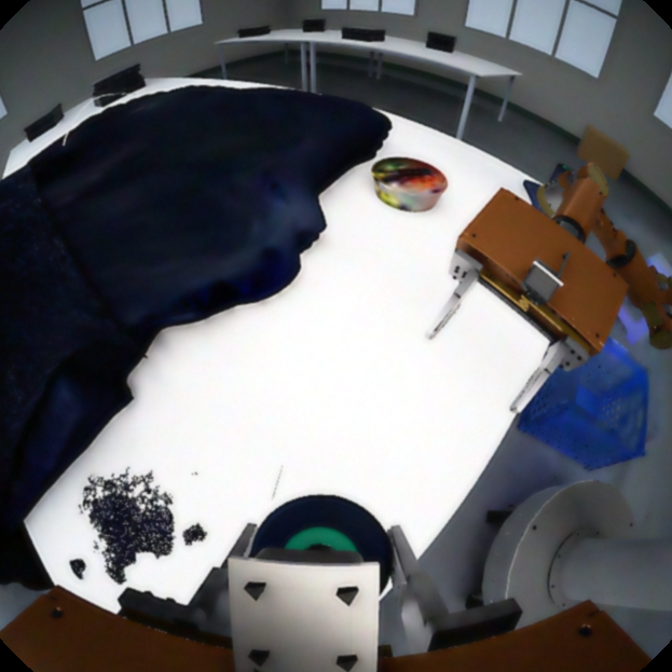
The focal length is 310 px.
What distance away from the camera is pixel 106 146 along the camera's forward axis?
0.30 m

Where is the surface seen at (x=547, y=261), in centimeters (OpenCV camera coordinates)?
(17.8, -6.3, 21.7)

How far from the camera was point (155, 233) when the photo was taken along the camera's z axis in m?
0.34

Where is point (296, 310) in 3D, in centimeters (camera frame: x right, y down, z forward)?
(-6.0, -3.9, 46.7)

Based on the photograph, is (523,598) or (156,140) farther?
(523,598)

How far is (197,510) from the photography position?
1.044 feet

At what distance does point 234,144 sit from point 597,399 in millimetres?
1655

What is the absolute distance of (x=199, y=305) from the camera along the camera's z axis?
0.36 m

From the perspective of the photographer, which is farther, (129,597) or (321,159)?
(321,159)

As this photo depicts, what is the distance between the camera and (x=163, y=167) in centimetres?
33.6

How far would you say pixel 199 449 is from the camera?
1.175 feet

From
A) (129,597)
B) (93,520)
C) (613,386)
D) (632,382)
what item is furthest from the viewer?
(613,386)

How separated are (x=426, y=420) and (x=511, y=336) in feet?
0.69

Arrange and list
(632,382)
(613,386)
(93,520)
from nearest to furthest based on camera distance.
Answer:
(93,520) → (632,382) → (613,386)

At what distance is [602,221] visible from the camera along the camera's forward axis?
28.6 cm

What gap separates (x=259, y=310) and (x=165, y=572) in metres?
0.40

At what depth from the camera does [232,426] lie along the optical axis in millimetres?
376

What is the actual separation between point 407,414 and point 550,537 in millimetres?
667

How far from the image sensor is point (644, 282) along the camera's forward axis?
0.29m

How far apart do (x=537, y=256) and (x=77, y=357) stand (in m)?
0.47

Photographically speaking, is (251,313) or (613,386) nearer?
(251,313)

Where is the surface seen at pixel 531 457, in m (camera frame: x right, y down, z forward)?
(0.761, 0.476, 0.991)

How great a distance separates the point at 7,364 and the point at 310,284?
44.6 cm
